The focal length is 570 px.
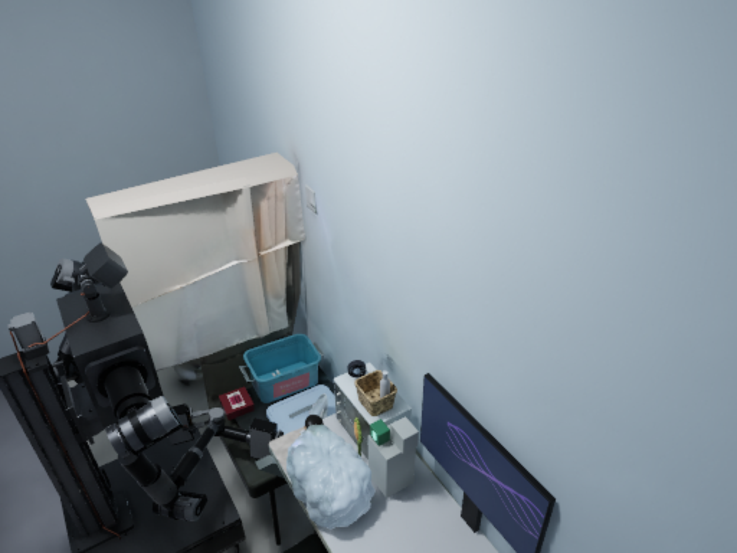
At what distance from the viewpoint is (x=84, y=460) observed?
1.77 m

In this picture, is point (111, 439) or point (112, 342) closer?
point (111, 439)

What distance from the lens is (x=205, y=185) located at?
1.92 meters

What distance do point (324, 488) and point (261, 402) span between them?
0.76m

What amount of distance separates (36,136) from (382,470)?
2.17 meters

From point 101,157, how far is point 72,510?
1651 mm

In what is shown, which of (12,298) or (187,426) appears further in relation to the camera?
(12,298)

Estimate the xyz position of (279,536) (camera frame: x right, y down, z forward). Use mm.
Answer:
(-360, 1056, 2315)

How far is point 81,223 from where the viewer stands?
9.433 ft

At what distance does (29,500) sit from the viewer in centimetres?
252.4

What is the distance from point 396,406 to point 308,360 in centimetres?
73.1

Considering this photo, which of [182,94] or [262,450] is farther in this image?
[182,94]

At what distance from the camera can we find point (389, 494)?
1666 millimetres

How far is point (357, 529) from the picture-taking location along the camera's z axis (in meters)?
1.59

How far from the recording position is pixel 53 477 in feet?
5.82

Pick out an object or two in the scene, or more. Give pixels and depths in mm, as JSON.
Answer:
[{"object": "wicker basket", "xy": [363, 383], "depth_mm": 1729}, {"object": "teal storage bin", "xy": [288, 357], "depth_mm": 2374}, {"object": "dark red gift box", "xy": [232, 405], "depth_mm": 2170}, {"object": "white bag", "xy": [327, 488], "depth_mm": 1539}]

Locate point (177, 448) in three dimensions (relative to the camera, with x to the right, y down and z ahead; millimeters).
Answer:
(-765, 690, 2284)

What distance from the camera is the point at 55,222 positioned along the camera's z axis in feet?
9.20
